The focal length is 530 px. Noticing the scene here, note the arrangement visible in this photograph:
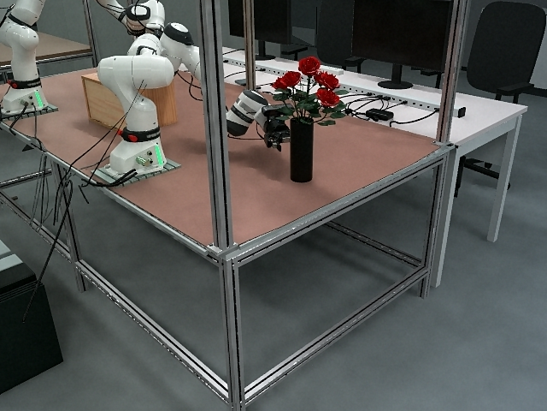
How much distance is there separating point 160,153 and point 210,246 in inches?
23.50

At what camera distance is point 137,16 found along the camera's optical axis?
97.82 inches

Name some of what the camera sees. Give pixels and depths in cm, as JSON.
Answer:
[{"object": "rose bouquet", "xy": [333, 100], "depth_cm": 158.2}, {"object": "black adapter", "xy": [374, 113], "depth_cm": 244.2}, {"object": "black vase", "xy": [305, 172], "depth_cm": 180.4}]

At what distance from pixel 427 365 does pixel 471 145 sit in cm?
95.4

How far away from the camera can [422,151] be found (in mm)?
2065

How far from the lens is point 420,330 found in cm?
226.6

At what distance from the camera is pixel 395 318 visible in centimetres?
233.8

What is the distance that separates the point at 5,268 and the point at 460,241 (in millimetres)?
2238

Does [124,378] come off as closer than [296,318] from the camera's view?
Yes

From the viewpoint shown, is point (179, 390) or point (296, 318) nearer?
point (179, 390)

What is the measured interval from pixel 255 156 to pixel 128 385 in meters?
1.000

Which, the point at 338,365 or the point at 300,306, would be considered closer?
the point at 338,365

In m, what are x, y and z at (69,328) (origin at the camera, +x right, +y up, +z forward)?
(-0.891, -0.536, 2.313)

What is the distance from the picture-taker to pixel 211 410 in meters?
1.901

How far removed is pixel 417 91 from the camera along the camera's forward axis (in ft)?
9.459

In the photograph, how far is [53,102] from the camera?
108.90 inches

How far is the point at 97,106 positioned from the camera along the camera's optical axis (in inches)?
94.20

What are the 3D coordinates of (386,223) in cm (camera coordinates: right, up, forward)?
(66.6, -10.3, 311.4)
